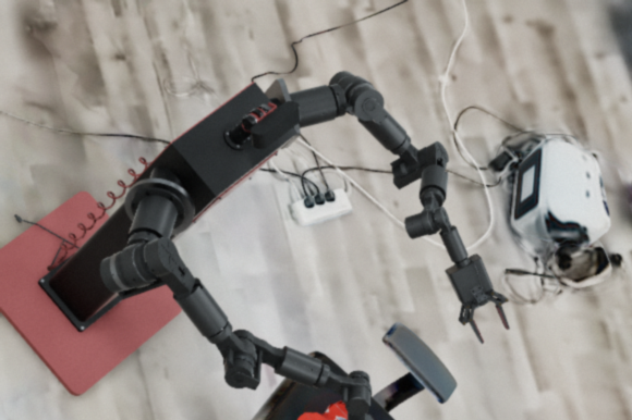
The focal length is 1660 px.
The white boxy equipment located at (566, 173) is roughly thirty-two centimetres across.
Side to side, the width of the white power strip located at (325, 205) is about nine centimetres.
